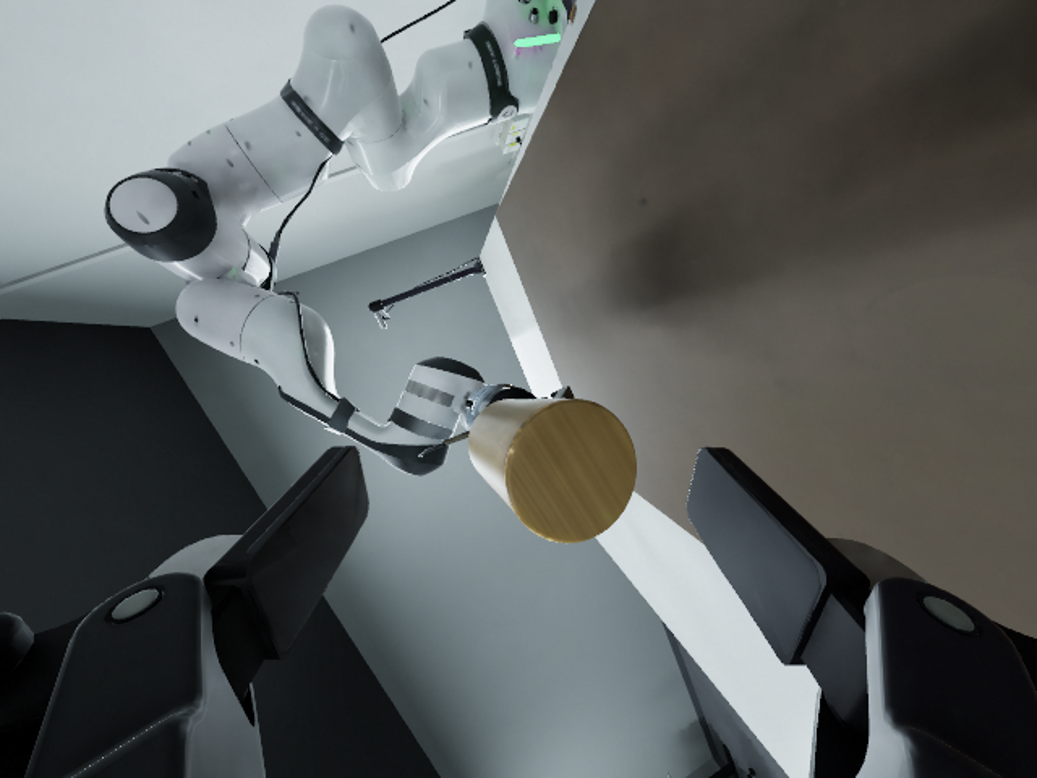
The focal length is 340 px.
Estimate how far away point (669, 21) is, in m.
0.294
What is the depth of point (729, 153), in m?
0.294
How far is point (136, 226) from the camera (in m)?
0.390
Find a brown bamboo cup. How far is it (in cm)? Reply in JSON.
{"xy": [538, 477], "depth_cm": 17.9}
